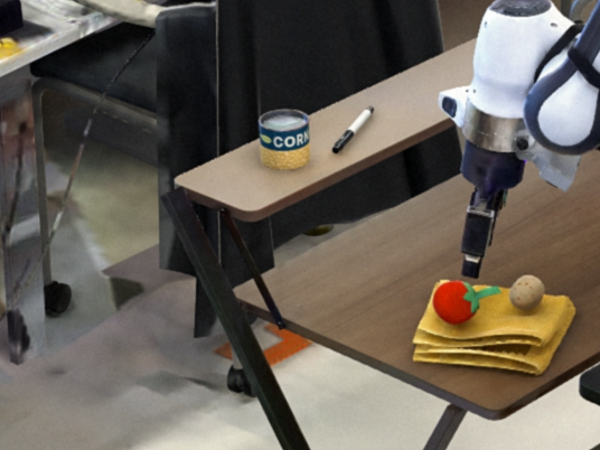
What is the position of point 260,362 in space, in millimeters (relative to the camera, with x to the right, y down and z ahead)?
(-50, 172, 3990)

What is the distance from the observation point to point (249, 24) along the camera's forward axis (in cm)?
492.1

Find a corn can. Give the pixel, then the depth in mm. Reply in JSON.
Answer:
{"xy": [287, 137], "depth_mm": 4012}

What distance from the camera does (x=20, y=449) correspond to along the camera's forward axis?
5.062 meters

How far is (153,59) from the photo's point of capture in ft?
17.197

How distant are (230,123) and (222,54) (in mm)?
112

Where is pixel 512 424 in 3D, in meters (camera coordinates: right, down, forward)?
(0.341, 0.321, 5.103)

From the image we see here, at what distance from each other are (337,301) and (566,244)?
331 mm

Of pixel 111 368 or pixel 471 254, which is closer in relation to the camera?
pixel 471 254

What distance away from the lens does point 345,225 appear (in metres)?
5.751

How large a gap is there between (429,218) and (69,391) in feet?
3.968

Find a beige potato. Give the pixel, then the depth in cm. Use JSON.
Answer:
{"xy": [530, 297], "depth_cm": 388.3}

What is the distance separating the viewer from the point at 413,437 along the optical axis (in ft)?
16.645

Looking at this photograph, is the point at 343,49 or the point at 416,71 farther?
the point at 343,49

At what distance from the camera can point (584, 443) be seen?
5045mm

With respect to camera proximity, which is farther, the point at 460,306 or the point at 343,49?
the point at 343,49

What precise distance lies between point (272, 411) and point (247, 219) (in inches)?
9.65

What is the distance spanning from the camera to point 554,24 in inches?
144.09

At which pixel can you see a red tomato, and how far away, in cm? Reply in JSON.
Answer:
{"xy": [455, 300], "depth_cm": 385.9}

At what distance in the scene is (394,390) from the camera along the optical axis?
5210 mm
